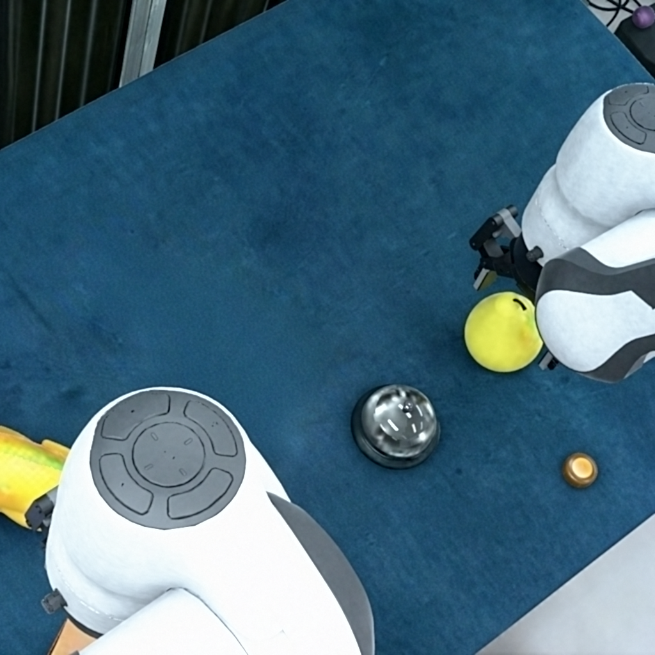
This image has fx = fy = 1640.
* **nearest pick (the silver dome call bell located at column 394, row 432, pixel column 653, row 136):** Pixel column 653, row 136.
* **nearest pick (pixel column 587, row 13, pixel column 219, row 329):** Pixel column 219, row 329.
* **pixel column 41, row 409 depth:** 1.41 m.
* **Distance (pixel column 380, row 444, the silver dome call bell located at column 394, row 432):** 0.02 m.
